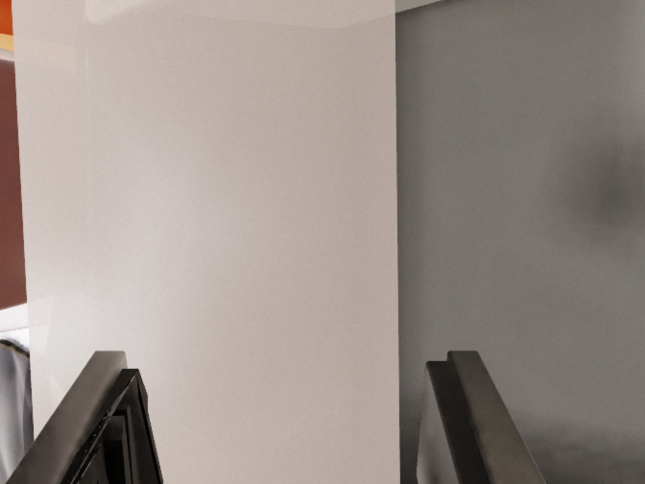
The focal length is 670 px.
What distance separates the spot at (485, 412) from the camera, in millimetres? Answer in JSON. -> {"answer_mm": 73}
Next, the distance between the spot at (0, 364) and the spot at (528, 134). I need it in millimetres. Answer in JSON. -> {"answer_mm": 455}
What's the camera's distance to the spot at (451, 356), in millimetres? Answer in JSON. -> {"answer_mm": 84}
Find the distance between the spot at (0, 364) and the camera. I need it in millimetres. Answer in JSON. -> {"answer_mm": 494}
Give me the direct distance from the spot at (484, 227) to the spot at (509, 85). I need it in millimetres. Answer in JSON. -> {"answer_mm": 35}
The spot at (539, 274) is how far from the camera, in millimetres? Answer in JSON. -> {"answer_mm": 160}
